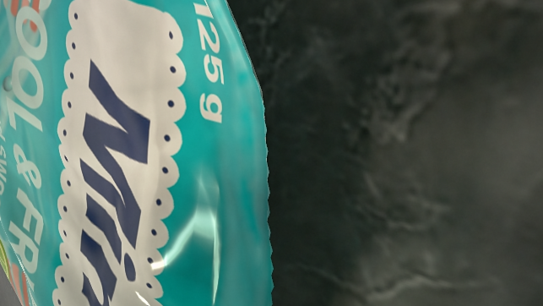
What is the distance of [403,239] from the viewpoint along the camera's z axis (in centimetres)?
10.7

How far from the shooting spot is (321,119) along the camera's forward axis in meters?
0.12

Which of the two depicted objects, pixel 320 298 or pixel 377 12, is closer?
pixel 377 12

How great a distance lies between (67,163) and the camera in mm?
130

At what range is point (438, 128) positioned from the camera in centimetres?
9.4

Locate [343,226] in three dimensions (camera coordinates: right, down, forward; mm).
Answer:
(11, 11, 119)

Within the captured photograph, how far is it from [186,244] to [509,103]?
52 millimetres

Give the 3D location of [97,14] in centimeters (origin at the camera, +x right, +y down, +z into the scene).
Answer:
(-2.6, -2.1, 11.2)

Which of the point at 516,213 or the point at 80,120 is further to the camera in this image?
the point at 80,120

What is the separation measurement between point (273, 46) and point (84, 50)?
3.0 cm

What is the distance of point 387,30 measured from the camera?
0.319ft

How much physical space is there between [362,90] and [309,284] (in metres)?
0.04

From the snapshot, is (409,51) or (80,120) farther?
(80,120)

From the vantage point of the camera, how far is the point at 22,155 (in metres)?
0.14

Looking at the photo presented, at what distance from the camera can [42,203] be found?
5.51 inches

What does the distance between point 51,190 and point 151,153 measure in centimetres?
3.5

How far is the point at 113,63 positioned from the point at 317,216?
41 millimetres

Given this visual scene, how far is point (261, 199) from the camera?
0.09 metres

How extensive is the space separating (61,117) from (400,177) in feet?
0.19

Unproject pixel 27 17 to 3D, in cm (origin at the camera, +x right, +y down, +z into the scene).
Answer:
(-4.2, -2.3, 12.9)

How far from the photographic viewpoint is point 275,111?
0.13 meters
